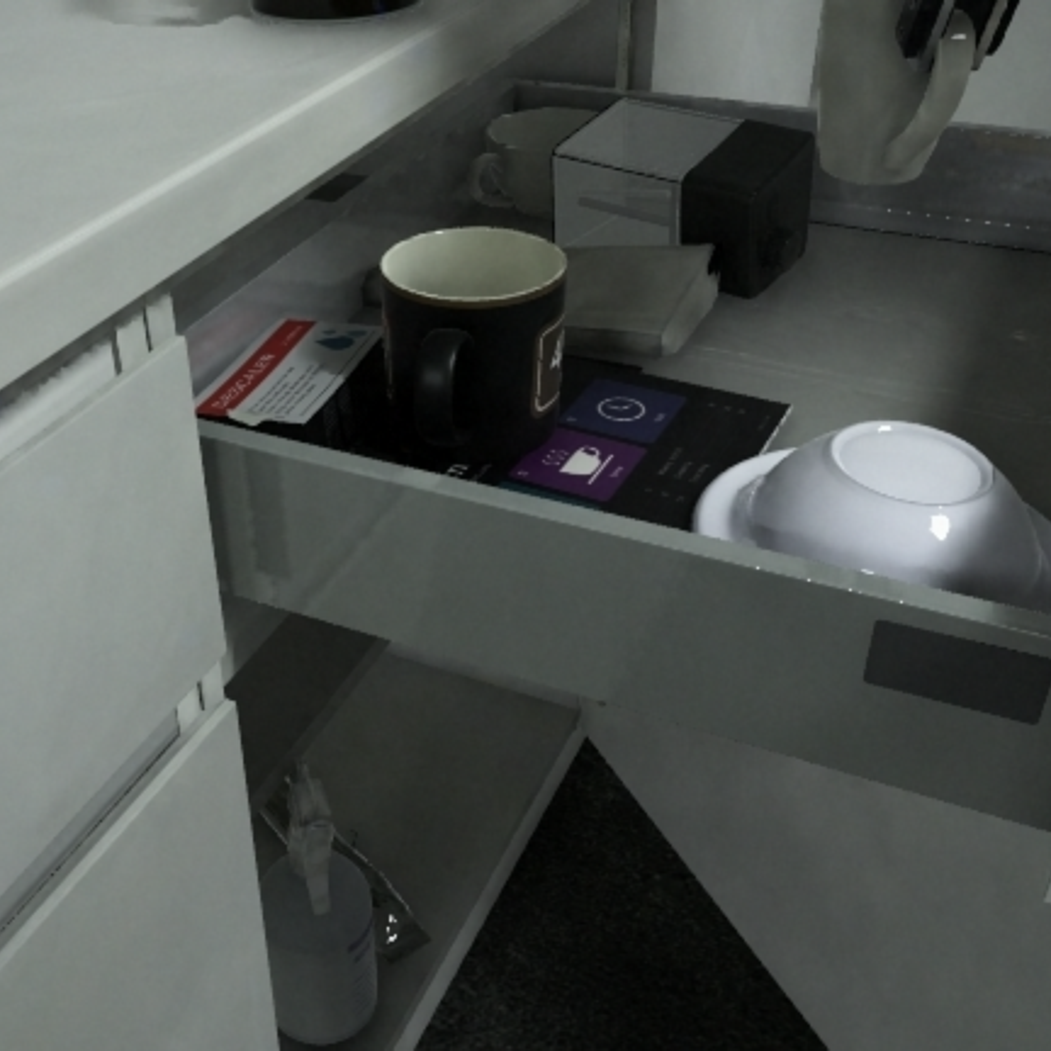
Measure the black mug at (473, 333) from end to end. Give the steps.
Actual size ≈ 12.6 cm
Edges: (473, 226), (473, 464)
Size in pixels = 464 − 226 = 238 px
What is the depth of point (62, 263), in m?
0.444
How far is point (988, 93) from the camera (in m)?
1.437
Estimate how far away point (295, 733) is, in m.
0.909
